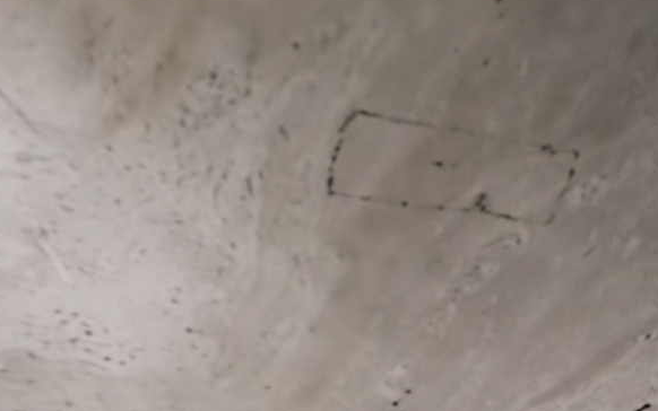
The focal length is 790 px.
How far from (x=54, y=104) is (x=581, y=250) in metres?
0.119

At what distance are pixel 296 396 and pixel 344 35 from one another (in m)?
0.088

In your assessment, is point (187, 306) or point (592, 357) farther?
point (592, 357)

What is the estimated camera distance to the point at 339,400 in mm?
189

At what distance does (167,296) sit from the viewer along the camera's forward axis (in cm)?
16.4

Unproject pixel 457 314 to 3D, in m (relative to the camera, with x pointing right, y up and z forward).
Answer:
(0.030, -0.026, 0.184)

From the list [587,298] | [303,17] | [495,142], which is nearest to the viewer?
[303,17]

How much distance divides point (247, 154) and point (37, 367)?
65 mm

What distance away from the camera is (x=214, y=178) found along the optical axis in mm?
153

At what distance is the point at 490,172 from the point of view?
16.6 cm

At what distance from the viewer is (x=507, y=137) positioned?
163mm

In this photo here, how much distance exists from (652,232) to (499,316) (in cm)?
4.1

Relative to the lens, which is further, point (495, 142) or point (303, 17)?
point (495, 142)

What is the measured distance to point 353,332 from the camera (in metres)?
0.180

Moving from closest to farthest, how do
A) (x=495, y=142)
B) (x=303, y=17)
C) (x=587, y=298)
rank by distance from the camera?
(x=303, y=17)
(x=495, y=142)
(x=587, y=298)

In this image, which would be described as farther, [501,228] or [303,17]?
[501,228]

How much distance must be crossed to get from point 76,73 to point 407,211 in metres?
0.071

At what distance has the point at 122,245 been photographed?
15.5cm

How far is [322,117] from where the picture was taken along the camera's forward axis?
15.2 centimetres

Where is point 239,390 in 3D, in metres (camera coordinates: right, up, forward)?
(-0.021, -0.043, 0.181)

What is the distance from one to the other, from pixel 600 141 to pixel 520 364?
2.43 inches

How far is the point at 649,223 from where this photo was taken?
0.602ft

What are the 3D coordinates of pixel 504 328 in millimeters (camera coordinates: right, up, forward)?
(43, -30, 190)
